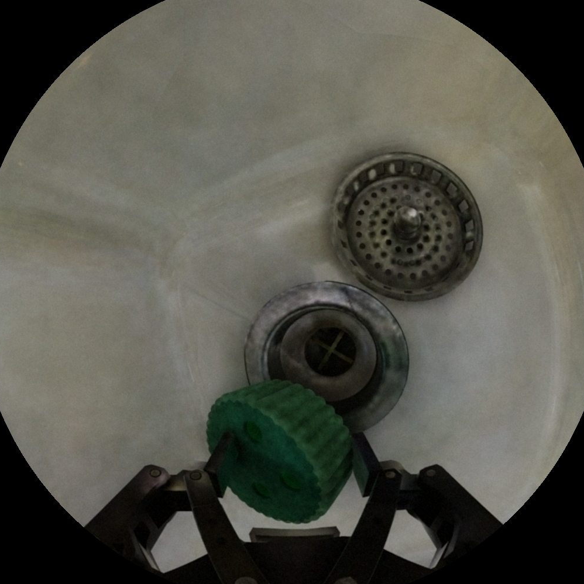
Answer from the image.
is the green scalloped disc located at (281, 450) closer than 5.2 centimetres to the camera No
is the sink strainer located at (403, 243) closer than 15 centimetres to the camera Yes
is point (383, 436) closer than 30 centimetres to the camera Yes
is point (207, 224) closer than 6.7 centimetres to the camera No
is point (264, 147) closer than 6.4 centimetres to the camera No
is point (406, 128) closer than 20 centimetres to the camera Yes
